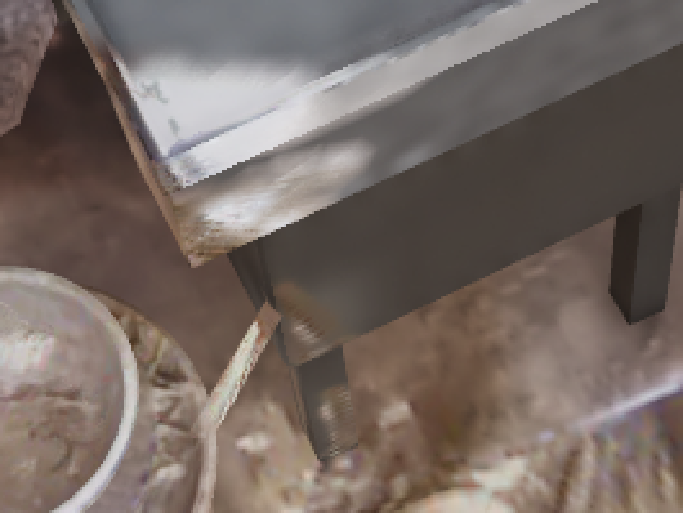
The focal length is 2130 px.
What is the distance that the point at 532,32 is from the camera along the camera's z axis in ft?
3.651

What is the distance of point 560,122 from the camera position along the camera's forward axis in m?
1.418

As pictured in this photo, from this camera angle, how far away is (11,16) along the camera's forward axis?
1.310 metres

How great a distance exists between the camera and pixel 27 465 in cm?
143.0

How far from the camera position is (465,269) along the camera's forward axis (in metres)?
1.538

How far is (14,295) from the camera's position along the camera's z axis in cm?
143.1

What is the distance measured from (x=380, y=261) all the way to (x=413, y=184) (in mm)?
89

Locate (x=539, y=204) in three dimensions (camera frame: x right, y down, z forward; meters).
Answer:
(0.141, -0.037, 1.507)

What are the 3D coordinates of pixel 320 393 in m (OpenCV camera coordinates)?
(-0.016, 0.104, 1.632)

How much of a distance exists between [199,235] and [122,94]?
101mm

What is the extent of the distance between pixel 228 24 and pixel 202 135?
0.240ft

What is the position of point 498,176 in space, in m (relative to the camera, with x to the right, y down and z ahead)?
(0.107, -0.054, 1.442)

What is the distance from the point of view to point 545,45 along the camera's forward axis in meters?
1.130

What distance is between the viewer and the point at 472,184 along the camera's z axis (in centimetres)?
143.4

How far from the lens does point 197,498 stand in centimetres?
140.8
